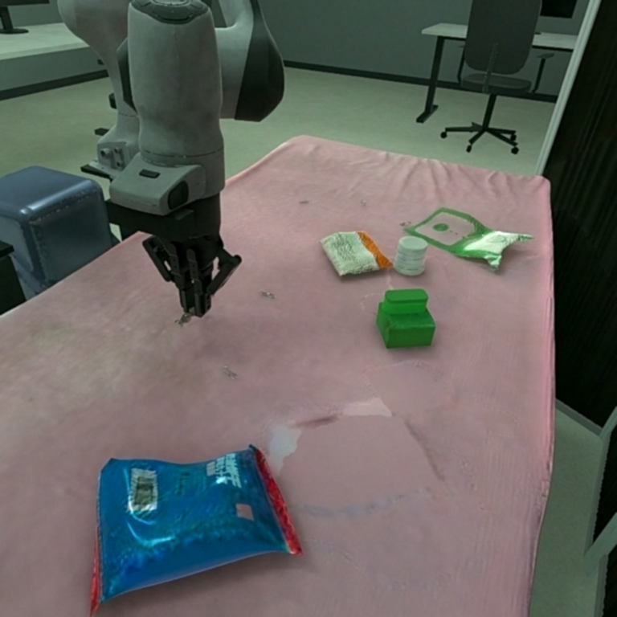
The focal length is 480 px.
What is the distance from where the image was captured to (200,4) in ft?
1.463

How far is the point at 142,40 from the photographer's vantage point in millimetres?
429

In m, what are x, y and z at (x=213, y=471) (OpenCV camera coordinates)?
(-0.086, 0.146, 0.435)

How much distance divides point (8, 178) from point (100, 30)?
14.25 inches

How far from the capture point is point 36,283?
0.988m

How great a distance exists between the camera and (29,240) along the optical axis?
3.081ft

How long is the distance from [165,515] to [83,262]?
80.6 cm

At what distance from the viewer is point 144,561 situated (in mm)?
375

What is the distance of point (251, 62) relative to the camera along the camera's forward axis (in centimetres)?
53.0

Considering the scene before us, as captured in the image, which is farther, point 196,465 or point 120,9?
point 120,9

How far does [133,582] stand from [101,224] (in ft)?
2.852

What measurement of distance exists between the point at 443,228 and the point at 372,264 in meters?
0.244

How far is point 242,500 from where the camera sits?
0.418 m

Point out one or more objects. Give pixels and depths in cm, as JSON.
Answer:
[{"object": "green toy block", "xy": [413, 319], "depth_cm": 67.0}, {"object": "pale green container", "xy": [402, 262], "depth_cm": 82.9}]

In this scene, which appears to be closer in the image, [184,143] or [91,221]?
[184,143]

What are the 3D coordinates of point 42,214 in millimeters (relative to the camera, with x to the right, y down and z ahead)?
(-513, -182, 936)

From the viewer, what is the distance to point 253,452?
0.480 metres

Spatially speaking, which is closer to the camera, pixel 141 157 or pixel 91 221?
pixel 141 157
